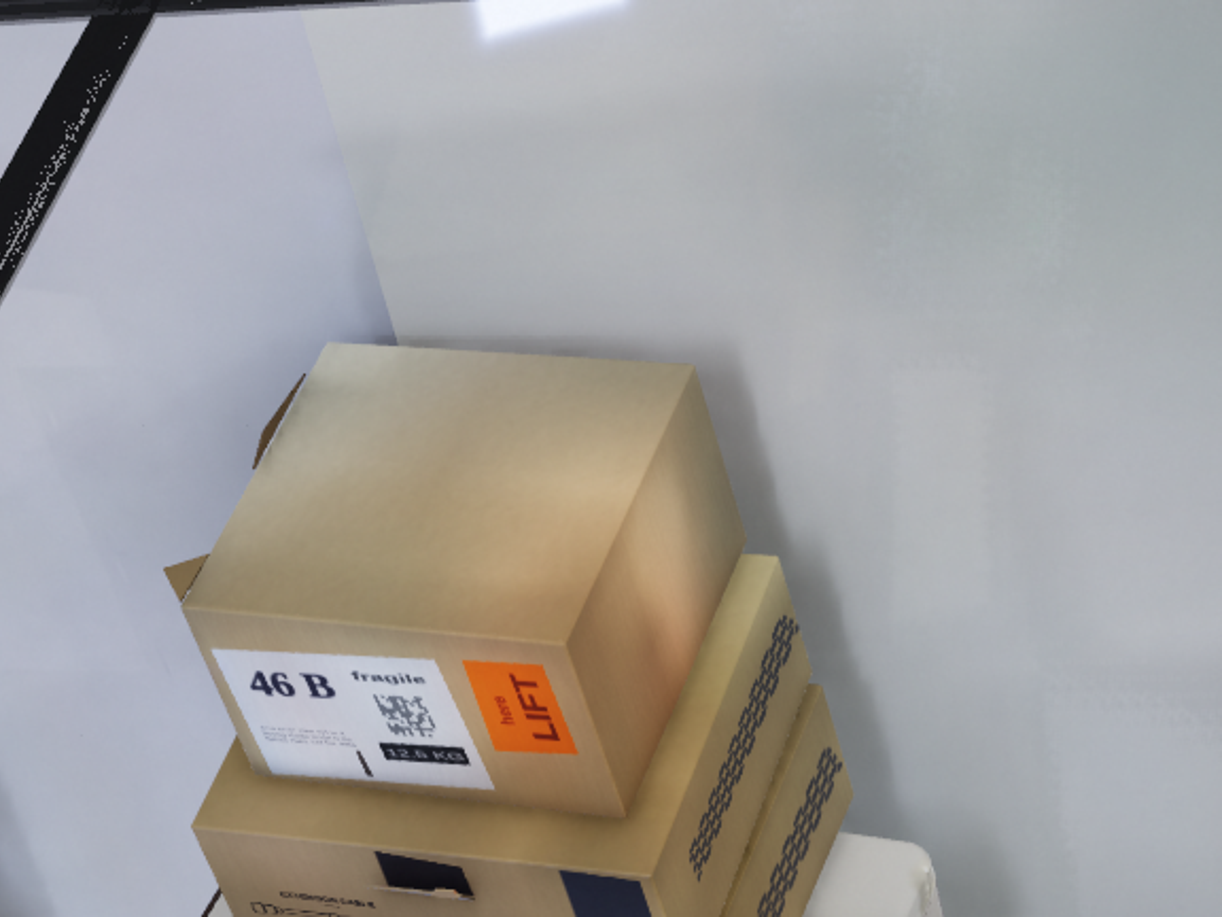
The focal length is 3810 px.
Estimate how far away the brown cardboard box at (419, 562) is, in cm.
238.7
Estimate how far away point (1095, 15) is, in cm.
219.1
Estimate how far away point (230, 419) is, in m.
2.581
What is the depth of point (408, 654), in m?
2.255
